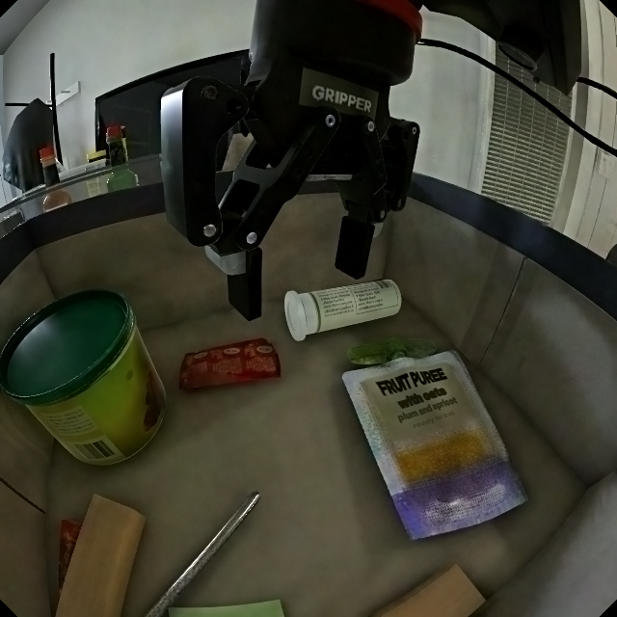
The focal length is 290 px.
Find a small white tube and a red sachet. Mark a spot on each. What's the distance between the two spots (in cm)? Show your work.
Small white tube: at (335, 303), depth ~ 20.6 cm
Red sachet: at (263, 359), depth ~ 19.6 cm
Offset in the image plane ~ 6.3 cm
Depth offset = 20.6 - 19.6 = 1.0 cm
Distance = sqrt(offset in the image plane**2 + depth offset**2) = sqrt(6.3**2 + 1.0**2) = 6.4 cm
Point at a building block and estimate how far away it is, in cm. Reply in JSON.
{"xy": [104, 555], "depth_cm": 7.1}
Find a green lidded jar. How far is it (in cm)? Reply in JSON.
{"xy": [99, 424], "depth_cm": 10.8}
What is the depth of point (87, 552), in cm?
6.9
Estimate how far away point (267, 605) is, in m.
0.075
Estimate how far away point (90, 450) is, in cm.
11.1
